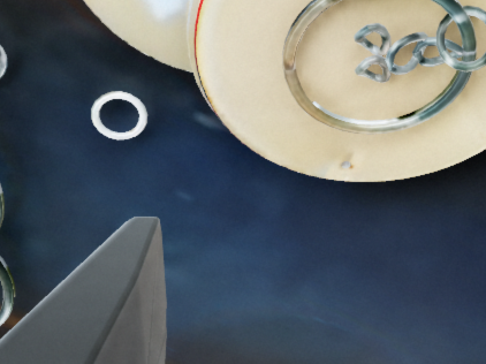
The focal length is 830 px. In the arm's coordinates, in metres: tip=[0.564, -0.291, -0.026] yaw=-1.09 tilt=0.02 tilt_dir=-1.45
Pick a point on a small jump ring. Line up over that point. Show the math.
Small jump ring: pixel (142, 112)
Spot straight below the gripper: (309, 85)
Error right in the picture ≈ -0.024 m
Error up in the picture ≈ -0.008 m
Picture right, in the arm's axes = (cos(yaw), sin(yaw)) = (cos(-1.09), sin(-1.09)) = (0.462, -0.887)
Picture up, in the arm's axes = (-sin(yaw), cos(yaw)) = (0.887, 0.462)
Move = error right × picture right + error up × picture up = -0.024 × (0.462, -0.887) + (-0.008) × (0.887, 0.462) = (-0.018, 0.018) m
Target = tip + move = (0.564, -0.291) + (-0.018, 0.018) = (0.546, -0.273) m
Distance to move = √((-0.018)² + 0.018²) = 0.025 m
Lined up already (within 0.02 m)? 0.025 ≥ 0.02, so no
